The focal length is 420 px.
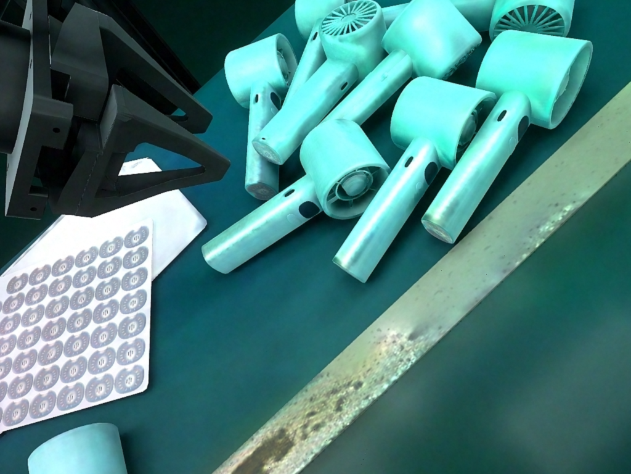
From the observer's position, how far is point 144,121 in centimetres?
18.3

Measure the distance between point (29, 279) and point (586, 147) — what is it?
496mm

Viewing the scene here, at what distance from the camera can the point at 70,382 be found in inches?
13.54

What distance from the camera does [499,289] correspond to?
10.17 inches

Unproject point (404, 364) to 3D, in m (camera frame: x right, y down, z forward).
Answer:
(0.055, 0.078, 0.258)

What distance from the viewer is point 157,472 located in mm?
289

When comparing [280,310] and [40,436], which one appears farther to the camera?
[40,436]

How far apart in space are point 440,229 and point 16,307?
1.322 ft

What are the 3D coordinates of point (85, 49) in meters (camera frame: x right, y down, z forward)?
(-0.105, -0.086, 0.191)

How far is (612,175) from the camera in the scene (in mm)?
261

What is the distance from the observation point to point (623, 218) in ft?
0.820

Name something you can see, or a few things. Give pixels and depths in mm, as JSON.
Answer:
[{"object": "beige worn rail", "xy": [539, 210], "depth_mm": 268}, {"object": "handheld fan", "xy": [337, 174], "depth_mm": 273}]

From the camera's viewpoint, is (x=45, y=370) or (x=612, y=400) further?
(x=45, y=370)

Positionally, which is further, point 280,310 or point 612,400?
point 280,310

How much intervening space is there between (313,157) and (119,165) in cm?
13.2

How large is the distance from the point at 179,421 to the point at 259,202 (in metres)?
0.178

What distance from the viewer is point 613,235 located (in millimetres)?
248

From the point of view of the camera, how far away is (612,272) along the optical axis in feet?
0.788
